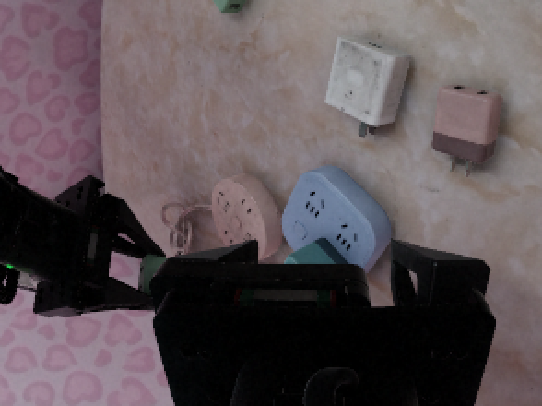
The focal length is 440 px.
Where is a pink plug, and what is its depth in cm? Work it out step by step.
Location: (476, 128)
Edge pixels: (459, 158), (471, 87)
Apparent span = √((471 − 459)² + (158 − 87)²) = 72 px
Actual span ≈ 4.9 cm
Distance from the camera = focal length × actual span ÷ apparent span = 440 × 4.9 ÷ 72 = 29.9 cm
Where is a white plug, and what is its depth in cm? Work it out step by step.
Location: (360, 72)
Edge pixels: (357, 117), (376, 40)
Apparent span = √((376 − 357)² + (117 − 40)²) = 79 px
Actual span ≈ 6.2 cm
Distance from the camera = focal length × actual span ÷ apparent span = 440 × 6.2 ÷ 79 = 34.5 cm
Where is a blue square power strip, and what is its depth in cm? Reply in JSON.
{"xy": [312, 214], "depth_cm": 39.8}
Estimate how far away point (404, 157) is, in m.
0.351
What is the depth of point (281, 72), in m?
0.419
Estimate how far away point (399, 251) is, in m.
0.198
